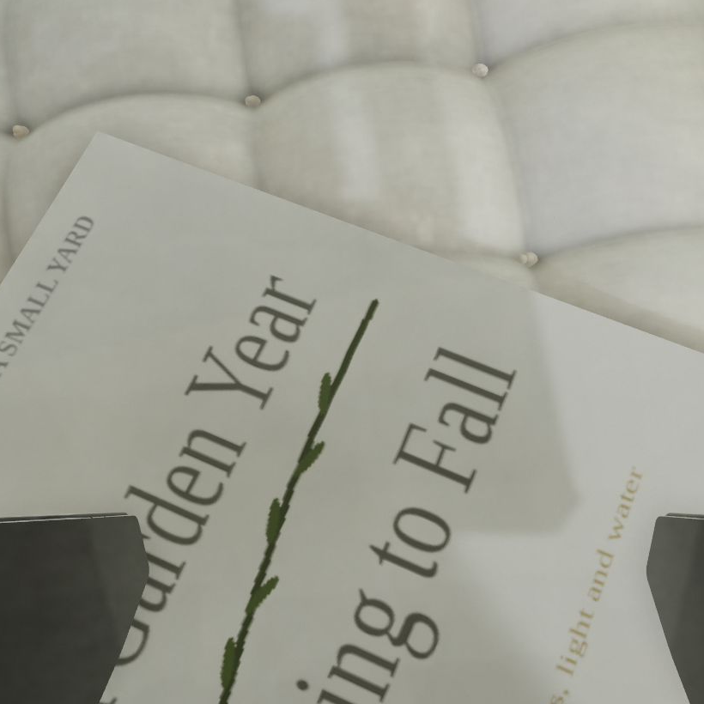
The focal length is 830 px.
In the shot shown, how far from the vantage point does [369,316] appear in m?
0.18

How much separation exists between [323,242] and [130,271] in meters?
0.04

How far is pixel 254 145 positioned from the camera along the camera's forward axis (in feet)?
0.78

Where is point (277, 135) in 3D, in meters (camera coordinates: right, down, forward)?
(-0.020, -0.061, 0.232)

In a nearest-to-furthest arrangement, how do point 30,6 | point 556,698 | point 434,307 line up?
point 556,698, point 434,307, point 30,6

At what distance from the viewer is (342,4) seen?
24.2cm

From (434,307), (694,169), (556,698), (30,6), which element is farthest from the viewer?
(30,6)

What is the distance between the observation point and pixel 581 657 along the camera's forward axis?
157 mm

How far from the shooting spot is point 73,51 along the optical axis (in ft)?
0.80

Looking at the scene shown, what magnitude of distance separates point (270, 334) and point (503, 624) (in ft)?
0.25

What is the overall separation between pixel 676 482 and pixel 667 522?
5.8cm

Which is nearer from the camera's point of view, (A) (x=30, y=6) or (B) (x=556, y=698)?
(B) (x=556, y=698)

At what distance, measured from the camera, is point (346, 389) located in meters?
0.17

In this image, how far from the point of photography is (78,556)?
0.328 feet

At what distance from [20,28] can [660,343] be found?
0.676 feet

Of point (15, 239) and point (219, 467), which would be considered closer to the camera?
point (219, 467)

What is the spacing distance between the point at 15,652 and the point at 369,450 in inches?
3.66

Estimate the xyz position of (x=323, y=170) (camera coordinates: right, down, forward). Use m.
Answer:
(-0.007, -0.049, 0.222)

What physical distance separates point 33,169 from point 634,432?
0.17 metres

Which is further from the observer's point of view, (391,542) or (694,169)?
(694,169)

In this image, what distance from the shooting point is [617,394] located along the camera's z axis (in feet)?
0.55

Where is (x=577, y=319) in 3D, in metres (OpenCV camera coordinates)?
(0.048, -0.007, 0.172)

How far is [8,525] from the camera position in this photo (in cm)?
8.4
